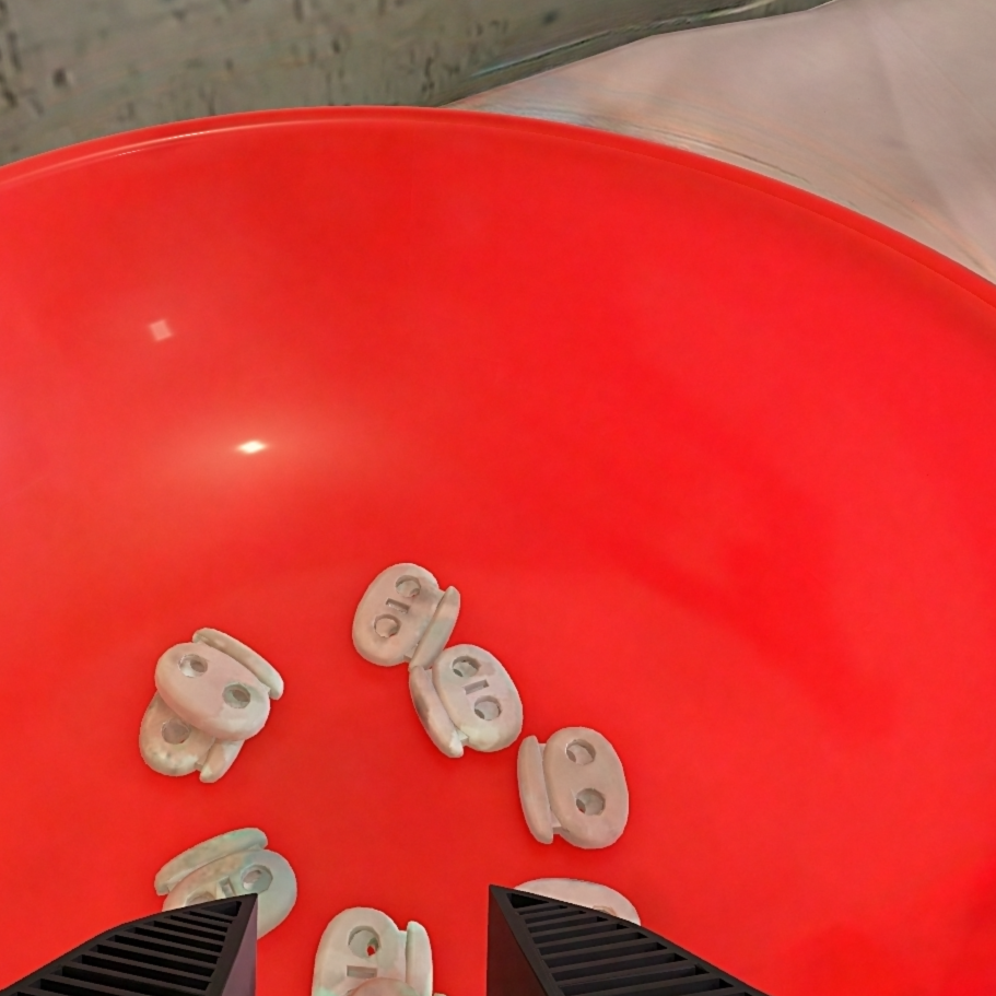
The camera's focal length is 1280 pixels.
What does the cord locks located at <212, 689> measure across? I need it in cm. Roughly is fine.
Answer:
2 cm
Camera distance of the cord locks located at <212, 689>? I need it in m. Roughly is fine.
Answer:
0.24 m
